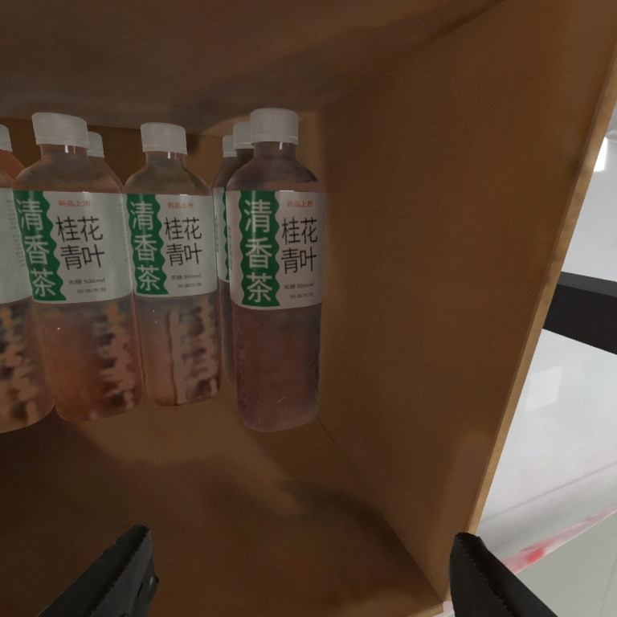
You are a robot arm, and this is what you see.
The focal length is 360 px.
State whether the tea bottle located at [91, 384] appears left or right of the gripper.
left
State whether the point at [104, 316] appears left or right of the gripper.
left
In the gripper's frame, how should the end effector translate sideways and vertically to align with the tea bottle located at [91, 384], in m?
left: 0.147 m, down: 0.055 m
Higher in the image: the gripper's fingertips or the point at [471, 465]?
the point at [471, 465]
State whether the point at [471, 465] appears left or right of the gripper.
right
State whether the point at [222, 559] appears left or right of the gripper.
left
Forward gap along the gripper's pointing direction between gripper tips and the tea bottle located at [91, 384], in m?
0.159 m
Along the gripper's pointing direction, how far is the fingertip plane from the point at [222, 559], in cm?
6.3 cm
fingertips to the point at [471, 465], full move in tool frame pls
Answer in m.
right: 0.060 m, down: 0.017 m, forward: 0.043 m
